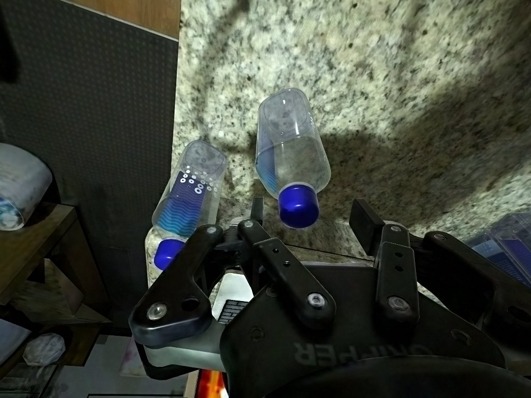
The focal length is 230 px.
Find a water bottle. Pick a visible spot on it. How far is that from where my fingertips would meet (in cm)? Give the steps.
Where the fingertips would meet: at (306, 205), depth ≈ 17.1 cm
Water bottle: at (296, 128), depth ≈ 20.0 cm
Forward = object depth − fingertip depth = 20.0 − 17.1 = 2.9 cm
Right of the fingertips ≈ -0.3 cm
Down from the fingertips ≈ -6.6 cm
Straight-line distance = √(forward² + right² + down²) = √(2.9² + (-0.3)² + (-6.6)²) = 7.2 cm
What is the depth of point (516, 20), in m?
0.234
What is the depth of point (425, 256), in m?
0.114
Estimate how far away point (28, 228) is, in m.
1.423
